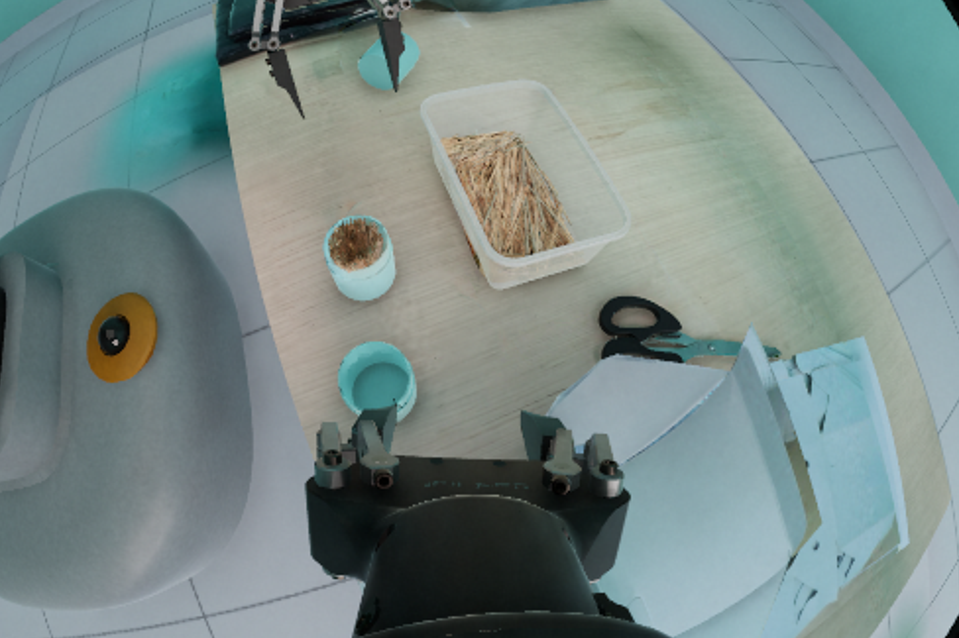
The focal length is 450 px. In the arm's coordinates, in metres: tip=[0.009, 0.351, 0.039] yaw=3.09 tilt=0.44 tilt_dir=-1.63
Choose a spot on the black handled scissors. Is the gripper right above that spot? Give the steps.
Black handled scissors: pixel (678, 354)
Where the gripper would land: (450, 432)
Error right in the image ≈ 0.193 m
Error up in the image ≈ 0.068 m
Image right, in the arm's axes = (cos(yaw), sin(yaw)) = (cos(3.09), sin(3.09)) = (-0.999, 0.052)
Image up, in the arm's axes = (-sin(yaw), cos(yaw)) = (-0.052, -0.999)
Move = error right · image right + error up · image up = 0.193 · (-0.999, 0.052) + 0.068 · (-0.052, -0.999) = (-0.196, -0.058) m
New position = tip + move = (0.009, 0.351) + (-0.196, -0.058) = (-0.187, 0.293) m
Distance to move = √((-0.196)² + (-0.058)²) = 0.204 m
Lined up (within 0.02 m)? 0.204 ≥ 0.02, so no
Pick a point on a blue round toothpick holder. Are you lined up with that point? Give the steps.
Blue round toothpick holder: pixel (348, 283)
Where the gripper would land: (450, 432)
Error right in the image ≈ -0.081 m
Error up in the image ≈ 0.103 m
Image right, in the arm's axes = (cos(yaw), sin(yaw)) = (cos(3.09), sin(3.09)) = (-0.999, 0.052)
Image up, in the arm's axes = (-sin(yaw), cos(yaw)) = (-0.052, -0.999)
Move = error right · image right + error up · image up = -0.081 · (-0.999, 0.052) + 0.103 · (-0.052, -0.999) = (0.076, -0.107) m
New position = tip + move = (0.009, 0.351) + (0.076, -0.107) = (0.085, 0.244) m
Distance to move = √(0.076² + (-0.107)²) = 0.131 m
Lined up (within 0.02 m)? 0.131 ≥ 0.02, so no
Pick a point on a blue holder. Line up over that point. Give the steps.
Blue holder: pixel (376, 368)
Where the gripper would land: (450, 432)
Error right in the image ≈ -0.058 m
Error up in the image ≈ 0.046 m
Image right, in the arm's axes = (cos(yaw), sin(yaw)) = (cos(3.09), sin(3.09)) = (-0.999, 0.052)
Image up, in the arm's axes = (-sin(yaw), cos(yaw)) = (-0.052, -0.999)
Move = error right · image right + error up · image up = -0.058 · (-0.999, 0.052) + 0.046 · (-0.052, -0.999) = (0.056, -0.049) m
New position = tip + move = (0.009, 0.351) + (0.056, -0.049) = (0.065, 0.302) m
Distance to move = √(0.056² + (-0.049)²) = 0.074 m
Lined up before the move (within 0.02 m)? 0.074 ≥ 0.02, so no
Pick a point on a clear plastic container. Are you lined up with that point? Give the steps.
Clear plastic container: pixel (559, 148)
Where the gripper would land: (450, 432)
Error right in the image ≈ 0.087 m
Error up in the image ≈ 0.243 m
Image right, in the arm's axes = (cos(yaw), sin(yaw)) = (cos(3.09), sin(3.09)) = (-0.999, 0.052)
Image up, in the arm's axes = (-sin(yaw), cos(yaw)) = (-0.052, -0.999)
Move = error right · image right + error up · image up = 0.087 · (-0.999, 0.052) + 0.243 · (-0.052, -0.999) = (-0.100, -0.238) m
New position = tip + move = (0.009, 0.351) + (-0.100, -0.238) = (-0.091, 0.113) m
Distance to move = √((-0.100)² + (-0.238)²) = 0.258 m
Lined up (within 0.02 m)? 0.258 ≥ 0.02, so no
